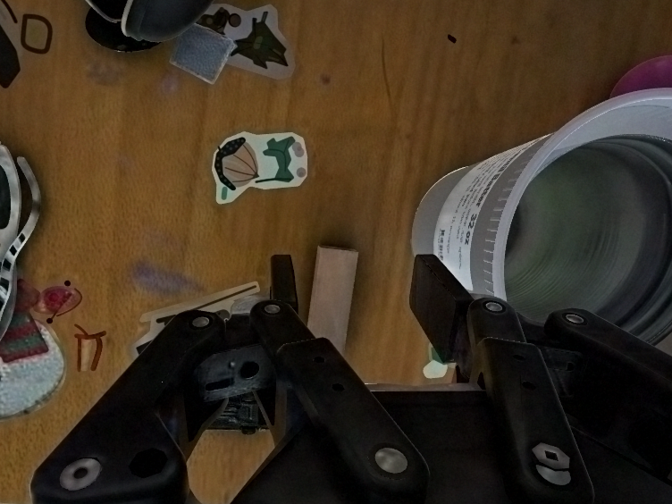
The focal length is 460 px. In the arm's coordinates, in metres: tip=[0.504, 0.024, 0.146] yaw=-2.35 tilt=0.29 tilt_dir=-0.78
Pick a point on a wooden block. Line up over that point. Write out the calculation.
Wooden block: at (335, 269)
Where the gripper would land: (311, 241)
Gap right in the picture ≈ 0.015 m
Gap up in the picture ≈ -0.016 m
Picture right, in the arm's axes = (cos(yaw), sin(yaw)) = (cos(-2.35), sin(-2.35)) = (-0.703, -0.711)
Picture up, in the arm's axes = (-sin(yaw), cos(yaw)) = (0.711, -0.703)
Move = gap right * picture right + gap up * picture up = 0.015 * (-0.703, -0.711) + (-0.016) * (0.711, -0.703) = (-0.022, 0.001) m
Goal = tip + move = (0.504, 0.024) + (-0.022, 0.001) = (0.482, 0.025) m
Length of the move = sqrt((-0.022)^2 + 0.001^2) = 0.022 m
Already lined up (within 0.02 m)? 0.022 >= 0.02, so no
